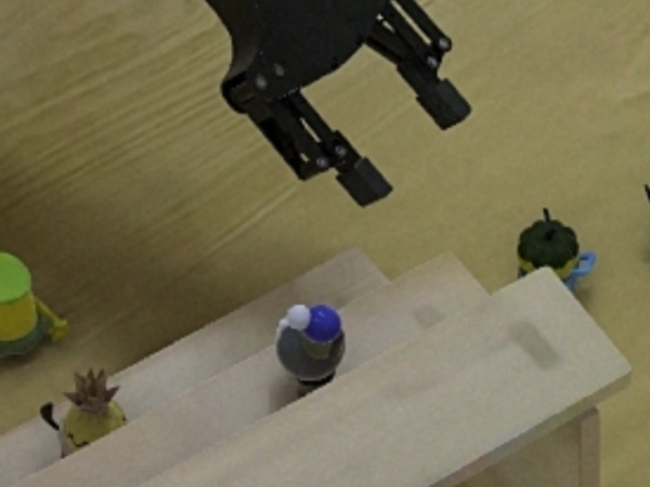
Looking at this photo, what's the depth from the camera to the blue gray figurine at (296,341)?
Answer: About 1.7 m.
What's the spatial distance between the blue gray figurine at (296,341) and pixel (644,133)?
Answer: About 0.3 m.
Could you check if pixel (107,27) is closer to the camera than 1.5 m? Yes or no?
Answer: No.
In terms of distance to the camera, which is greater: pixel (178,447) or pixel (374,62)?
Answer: Pixel (374,62).
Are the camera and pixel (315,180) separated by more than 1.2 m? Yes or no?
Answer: Yes.
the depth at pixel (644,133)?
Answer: About 2.0 m.
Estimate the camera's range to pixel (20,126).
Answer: About 2.0 m.
